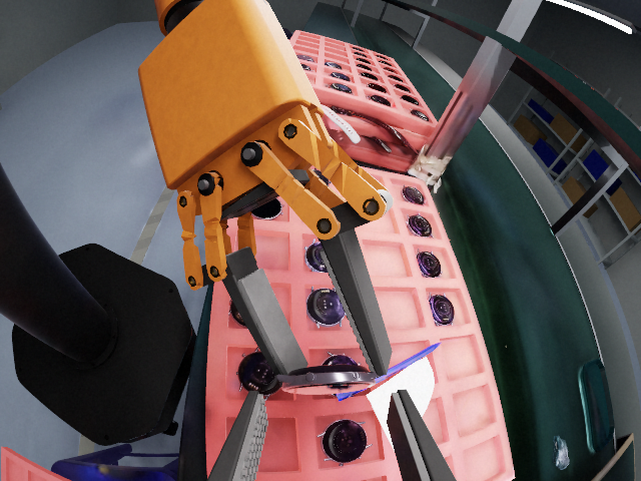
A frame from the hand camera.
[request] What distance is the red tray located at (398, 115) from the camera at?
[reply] 17.6 in.
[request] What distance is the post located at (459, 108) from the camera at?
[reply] 14.4 in.
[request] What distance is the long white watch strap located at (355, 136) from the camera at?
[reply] 16.7 in.
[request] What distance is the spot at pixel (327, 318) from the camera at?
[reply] 11.0 in.
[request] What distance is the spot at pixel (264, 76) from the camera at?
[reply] 3.7 in.
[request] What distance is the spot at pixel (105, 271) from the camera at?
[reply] 23.6 in.
